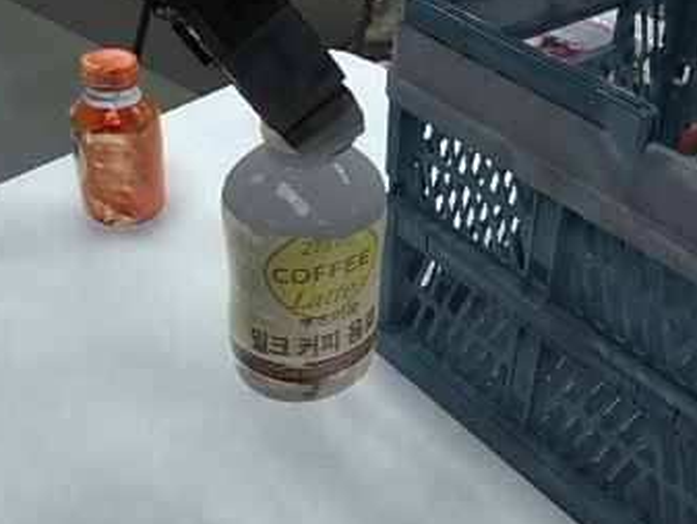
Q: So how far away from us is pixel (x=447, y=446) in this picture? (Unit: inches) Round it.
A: 26
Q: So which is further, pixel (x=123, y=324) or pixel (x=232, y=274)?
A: pixel (x=123, y=324)
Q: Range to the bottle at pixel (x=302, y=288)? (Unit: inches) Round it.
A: 15
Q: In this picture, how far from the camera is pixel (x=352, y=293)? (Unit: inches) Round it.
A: 16
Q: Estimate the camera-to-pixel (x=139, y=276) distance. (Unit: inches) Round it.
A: 30
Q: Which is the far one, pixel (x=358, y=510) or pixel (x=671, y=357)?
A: pixel (x=358, y=510)
